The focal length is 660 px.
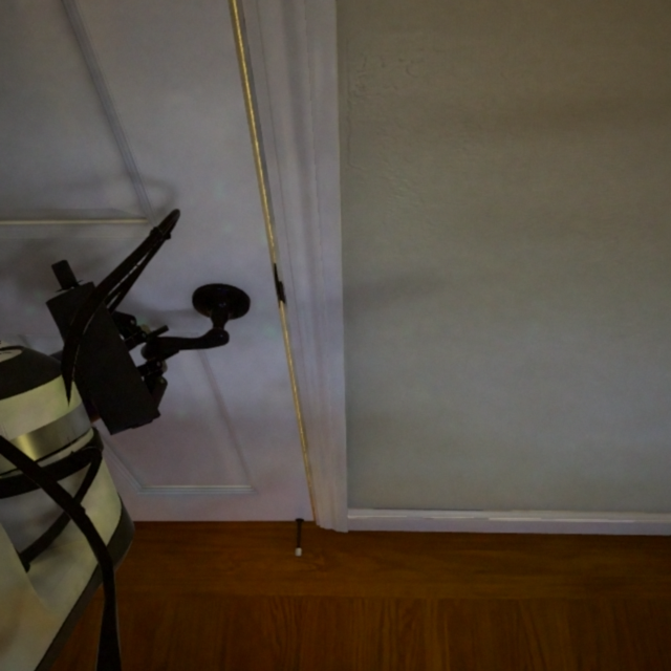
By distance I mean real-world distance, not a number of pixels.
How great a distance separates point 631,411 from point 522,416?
0.157m

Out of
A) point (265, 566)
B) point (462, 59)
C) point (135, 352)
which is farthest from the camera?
point (265, 566)

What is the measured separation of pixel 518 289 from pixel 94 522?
19.16 inches

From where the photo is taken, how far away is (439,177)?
580mm

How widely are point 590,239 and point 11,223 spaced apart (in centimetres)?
57.0

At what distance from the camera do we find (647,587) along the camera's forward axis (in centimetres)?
142.2

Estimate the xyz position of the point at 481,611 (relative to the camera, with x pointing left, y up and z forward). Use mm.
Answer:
(-312, -590, 1401)

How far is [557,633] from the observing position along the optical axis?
1376mm

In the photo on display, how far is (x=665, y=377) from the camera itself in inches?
34.68

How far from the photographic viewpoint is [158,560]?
4.812 feet

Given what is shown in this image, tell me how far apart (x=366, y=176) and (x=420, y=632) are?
3.670 ft

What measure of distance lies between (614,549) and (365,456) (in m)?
0.710

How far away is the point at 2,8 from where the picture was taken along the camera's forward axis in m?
0.449

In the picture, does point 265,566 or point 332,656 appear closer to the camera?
point 332,656

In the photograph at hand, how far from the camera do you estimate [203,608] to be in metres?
1.412

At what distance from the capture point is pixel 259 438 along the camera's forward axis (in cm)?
107.3

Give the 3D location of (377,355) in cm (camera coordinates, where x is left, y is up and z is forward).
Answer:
(-5.5, -2.6, 84.6)

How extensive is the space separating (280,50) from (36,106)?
0.670 ft

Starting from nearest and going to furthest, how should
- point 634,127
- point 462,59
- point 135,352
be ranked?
point 462,59, point 634,127, point 135,352

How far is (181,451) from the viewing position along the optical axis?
1.129m

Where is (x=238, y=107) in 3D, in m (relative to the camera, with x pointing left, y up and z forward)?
(0.076, 0.179, 0.514)

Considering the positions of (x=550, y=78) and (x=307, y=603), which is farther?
(x=307, y=603)

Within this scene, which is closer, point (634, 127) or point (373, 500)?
point (634, 127)
